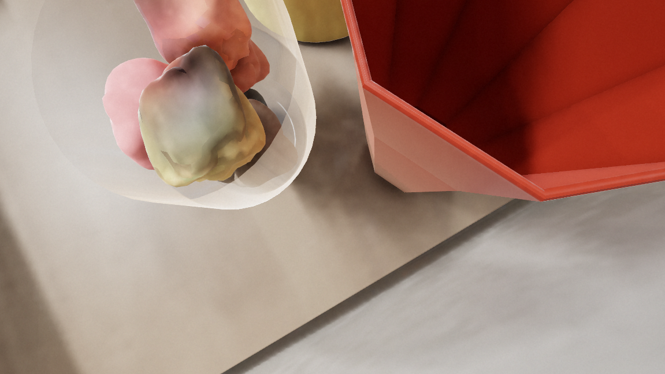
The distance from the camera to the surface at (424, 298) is 150 millimetres.
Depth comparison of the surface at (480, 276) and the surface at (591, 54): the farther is the surface at (480, 276).
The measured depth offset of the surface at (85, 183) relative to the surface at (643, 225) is 101 millimetres.
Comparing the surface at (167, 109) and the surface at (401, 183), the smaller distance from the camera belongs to the surface at (167, 109).
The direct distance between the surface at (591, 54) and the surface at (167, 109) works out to 119 millimetres.
